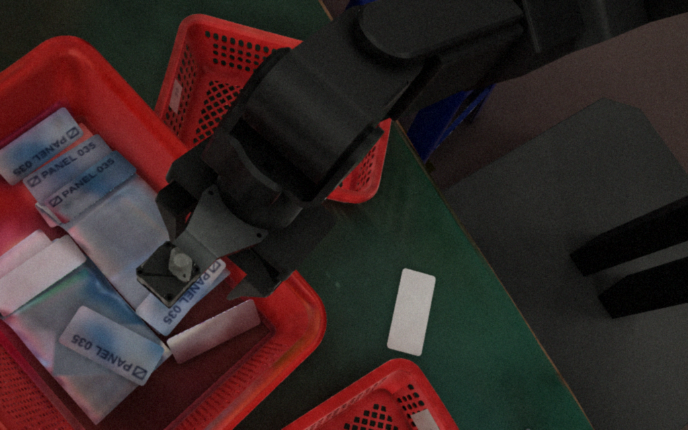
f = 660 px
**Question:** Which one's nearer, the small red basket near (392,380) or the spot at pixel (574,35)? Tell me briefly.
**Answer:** The spot at pixel (574,35), it seems.

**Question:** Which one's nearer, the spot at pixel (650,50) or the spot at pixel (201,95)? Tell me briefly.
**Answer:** The spot at pixel (201,95), it seems.

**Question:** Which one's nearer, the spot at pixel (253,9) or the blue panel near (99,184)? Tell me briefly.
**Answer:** The blue panel near (99,184), it seems.

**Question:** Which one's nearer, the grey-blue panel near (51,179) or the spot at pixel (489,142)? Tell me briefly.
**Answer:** The grey-blue panel near (51,179), it seems.

